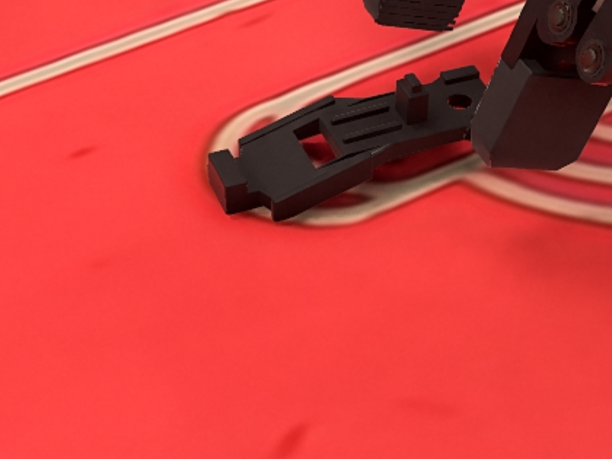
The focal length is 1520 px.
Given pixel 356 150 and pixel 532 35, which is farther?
pixel 356 150

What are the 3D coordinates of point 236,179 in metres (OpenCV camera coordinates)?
(-0.012, -0.008, 0.255)

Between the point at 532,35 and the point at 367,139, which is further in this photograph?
the point at 367,139

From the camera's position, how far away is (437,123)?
263 millimetres

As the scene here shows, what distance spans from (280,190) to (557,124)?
48mm

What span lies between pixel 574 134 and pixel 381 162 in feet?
0.113

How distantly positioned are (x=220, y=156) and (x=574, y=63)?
0.215 feet

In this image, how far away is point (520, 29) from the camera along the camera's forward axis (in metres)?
0.232

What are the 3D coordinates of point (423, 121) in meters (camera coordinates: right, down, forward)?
(0.020, -0.019, 0.264)

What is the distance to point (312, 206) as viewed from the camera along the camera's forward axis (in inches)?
10.14

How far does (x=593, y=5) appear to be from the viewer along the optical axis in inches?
8.73

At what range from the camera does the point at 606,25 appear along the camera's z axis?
0.706 feet

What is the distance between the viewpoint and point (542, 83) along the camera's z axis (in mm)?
232

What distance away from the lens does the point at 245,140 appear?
26.6cm

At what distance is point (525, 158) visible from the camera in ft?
0.792

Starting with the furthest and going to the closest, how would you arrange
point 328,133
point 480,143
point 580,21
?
point 328,133 > point 480,143 > point 580,21

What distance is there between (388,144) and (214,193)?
3.1cm

